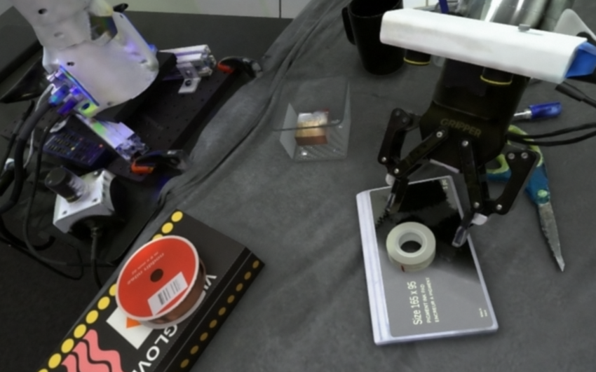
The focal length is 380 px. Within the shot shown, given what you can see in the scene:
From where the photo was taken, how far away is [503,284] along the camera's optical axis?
1.242 ft

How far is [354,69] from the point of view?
657 millimetres

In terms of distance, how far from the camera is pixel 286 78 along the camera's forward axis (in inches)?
27.46

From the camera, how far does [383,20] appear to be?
289 mm

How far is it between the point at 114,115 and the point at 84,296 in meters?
1.116

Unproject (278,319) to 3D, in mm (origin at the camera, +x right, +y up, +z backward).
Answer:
(-21, -156, -432)

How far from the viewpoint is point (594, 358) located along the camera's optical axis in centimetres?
31.6

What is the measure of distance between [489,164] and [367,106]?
0.213 metres

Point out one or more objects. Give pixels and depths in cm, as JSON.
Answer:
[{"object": "tape roll", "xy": [419, 260], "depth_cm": 38.5}, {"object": "red ribbon spool", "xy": [163, 265], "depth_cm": 42.5}]

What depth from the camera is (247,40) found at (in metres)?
0.840

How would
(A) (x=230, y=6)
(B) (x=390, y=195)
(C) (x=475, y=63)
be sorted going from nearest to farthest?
1. (C) (x=475, y=63)
2. (B) (x=390, y=195)
3. (A) (x=230, y=6)

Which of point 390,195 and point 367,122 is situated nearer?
point 390,195

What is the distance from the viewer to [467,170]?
13.07 inches

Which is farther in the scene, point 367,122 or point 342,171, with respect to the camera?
point 367,122

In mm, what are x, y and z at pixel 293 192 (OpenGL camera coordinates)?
(-4, -10, -541)

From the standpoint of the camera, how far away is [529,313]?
354mm

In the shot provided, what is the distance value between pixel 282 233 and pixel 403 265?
0.176 m

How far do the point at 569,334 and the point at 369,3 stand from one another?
1.747 feet
